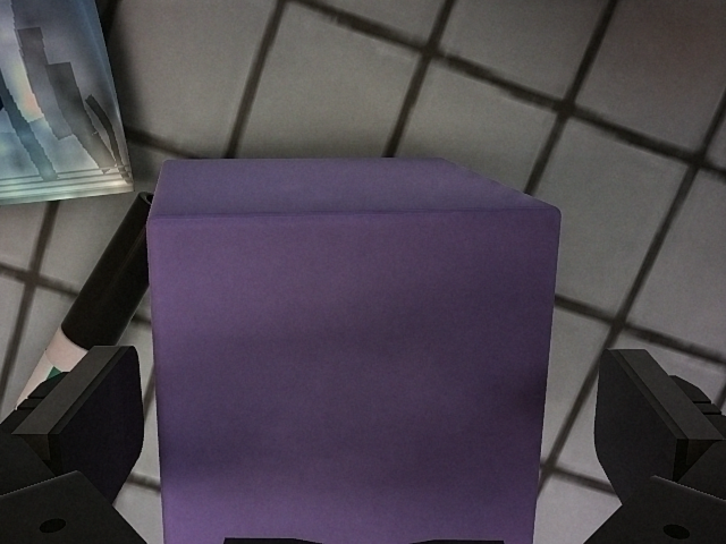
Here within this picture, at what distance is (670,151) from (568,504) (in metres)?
0.10

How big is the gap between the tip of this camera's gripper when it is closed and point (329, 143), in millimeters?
73

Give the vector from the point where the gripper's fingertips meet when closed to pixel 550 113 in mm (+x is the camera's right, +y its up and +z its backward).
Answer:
(47, 62, -47)

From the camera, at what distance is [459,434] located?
14.5cm

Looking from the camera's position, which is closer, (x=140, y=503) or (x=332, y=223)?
(x=332, y=223)

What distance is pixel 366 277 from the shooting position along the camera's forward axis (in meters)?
0.13

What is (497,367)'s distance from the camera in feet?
0.47

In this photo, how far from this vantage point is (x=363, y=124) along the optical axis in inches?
7.89

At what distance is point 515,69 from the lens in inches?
7.76

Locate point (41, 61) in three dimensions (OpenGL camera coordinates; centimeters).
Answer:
(-7.3, 4.8, -18.0)

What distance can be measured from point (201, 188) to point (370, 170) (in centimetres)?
4.3

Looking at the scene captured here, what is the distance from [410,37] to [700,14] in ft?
0.23

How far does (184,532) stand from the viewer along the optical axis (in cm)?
13.9

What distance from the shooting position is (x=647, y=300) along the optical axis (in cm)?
21.4

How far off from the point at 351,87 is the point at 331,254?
0.08 metres

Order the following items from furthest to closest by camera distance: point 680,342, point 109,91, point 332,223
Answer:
point 680,342 > point 109,91 > point 332,223

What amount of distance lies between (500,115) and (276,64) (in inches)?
2.28

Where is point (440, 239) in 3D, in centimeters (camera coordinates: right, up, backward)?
(1.3, 0.5, -13.4)

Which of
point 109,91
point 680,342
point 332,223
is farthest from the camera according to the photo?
point 680,342

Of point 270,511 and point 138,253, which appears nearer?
point 270,511

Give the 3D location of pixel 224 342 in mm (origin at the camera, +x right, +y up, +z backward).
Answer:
(-23, -12, -131)

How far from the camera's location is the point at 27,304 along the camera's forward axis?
0.21 metres

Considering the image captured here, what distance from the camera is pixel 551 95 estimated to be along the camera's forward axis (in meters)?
0.20

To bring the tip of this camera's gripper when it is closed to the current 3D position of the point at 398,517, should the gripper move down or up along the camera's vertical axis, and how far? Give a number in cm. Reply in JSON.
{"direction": "down", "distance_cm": 2.4}

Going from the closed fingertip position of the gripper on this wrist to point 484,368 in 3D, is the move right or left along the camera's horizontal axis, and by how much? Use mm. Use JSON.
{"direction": "right", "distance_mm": 21}

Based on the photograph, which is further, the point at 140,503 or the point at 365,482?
the point at 140,503

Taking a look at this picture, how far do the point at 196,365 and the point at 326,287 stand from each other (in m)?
0.03
